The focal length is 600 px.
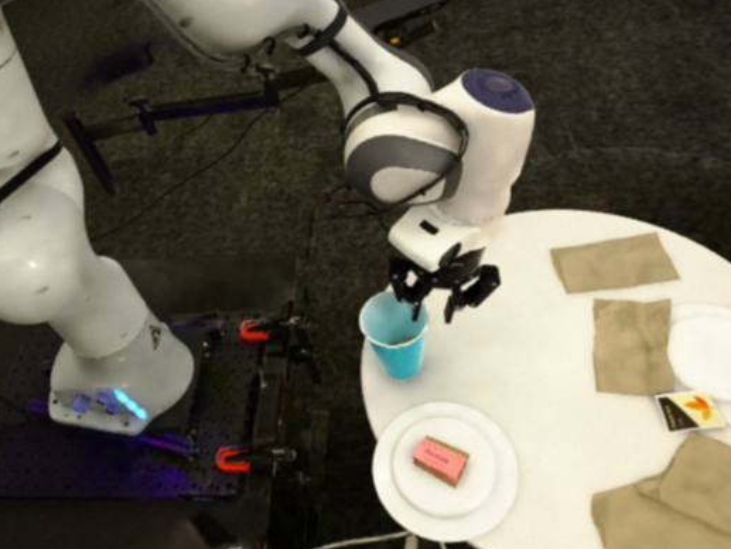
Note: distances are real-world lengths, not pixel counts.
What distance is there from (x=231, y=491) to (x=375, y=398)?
0.242 m

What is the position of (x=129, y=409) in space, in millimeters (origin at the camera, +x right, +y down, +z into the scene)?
(-333, 190, 825)

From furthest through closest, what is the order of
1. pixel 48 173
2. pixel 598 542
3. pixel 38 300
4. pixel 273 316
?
pixel 273 316 → pixel 598 542 → pixel 48 173 → pixel 38 300

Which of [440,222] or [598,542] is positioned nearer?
[440,222]

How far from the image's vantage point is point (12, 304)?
54.6cm

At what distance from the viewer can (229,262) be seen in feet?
3.665

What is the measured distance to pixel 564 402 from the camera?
85.8cm

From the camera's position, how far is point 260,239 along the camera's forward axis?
2.157m

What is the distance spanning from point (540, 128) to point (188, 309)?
5.655 feet

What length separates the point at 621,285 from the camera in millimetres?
966

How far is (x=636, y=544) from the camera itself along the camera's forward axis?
73.2cm

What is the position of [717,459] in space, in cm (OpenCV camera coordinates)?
(42.7, 22.4, 78.1)

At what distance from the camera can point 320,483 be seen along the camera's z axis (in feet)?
5.108

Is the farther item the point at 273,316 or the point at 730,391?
the point at 273,316

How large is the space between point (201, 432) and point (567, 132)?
1.890 meters

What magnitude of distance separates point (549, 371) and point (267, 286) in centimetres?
48.5

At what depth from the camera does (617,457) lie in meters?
0.802
